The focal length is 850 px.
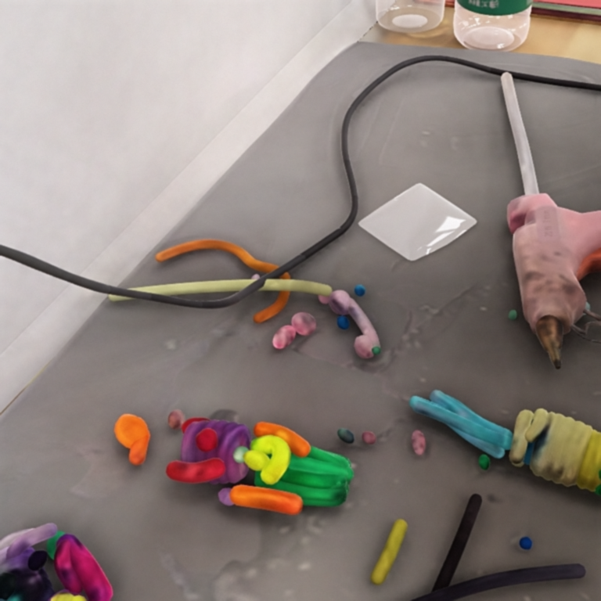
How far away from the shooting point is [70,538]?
1.121ft

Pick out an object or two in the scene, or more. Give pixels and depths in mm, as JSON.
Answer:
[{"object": "glossy whitish square", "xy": [413, 235], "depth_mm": 498}, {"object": "short black rod", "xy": [461, 544], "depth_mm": 347}, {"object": "white glue stick", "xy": [520, 145], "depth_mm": 550}, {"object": "dark grey power cord", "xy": [282, 269], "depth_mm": 481}, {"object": "pink hot glue gun", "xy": [556, 293], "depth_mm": 428}]

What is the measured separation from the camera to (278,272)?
0.478 metres

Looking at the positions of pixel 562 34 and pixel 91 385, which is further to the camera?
pixel 562 34

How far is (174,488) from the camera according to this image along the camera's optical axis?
0.385m

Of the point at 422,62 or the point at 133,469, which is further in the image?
the point at 422,62

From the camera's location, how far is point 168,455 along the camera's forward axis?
1.316ft

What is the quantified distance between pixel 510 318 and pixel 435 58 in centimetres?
28.5

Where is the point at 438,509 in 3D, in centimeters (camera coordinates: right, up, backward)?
(6.0, -9.0, -36.6)

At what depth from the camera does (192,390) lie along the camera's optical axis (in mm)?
431

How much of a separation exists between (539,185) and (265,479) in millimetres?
289

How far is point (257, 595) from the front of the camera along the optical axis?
34.1cm

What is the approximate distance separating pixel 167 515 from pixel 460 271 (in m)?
0.214

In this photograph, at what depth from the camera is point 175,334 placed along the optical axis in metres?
0.466

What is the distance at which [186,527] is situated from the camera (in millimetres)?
368

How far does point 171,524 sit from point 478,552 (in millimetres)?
131

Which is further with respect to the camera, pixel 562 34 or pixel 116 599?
pixel 562 34

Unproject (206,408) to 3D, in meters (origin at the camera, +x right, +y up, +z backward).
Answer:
(-0.047, -0.053, -0.421)
